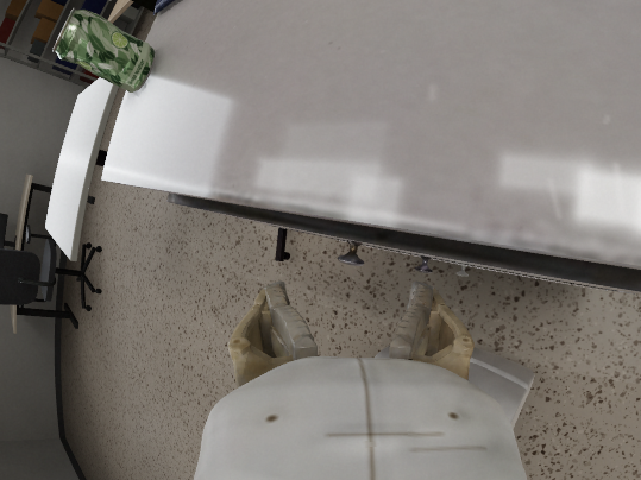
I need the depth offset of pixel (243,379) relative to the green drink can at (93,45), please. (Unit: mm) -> Approx. -163 mm
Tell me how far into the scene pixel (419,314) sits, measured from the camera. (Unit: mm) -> Approx. 156 mm
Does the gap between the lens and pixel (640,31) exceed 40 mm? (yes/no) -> Yes
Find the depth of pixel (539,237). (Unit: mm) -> Approx. 109 mm
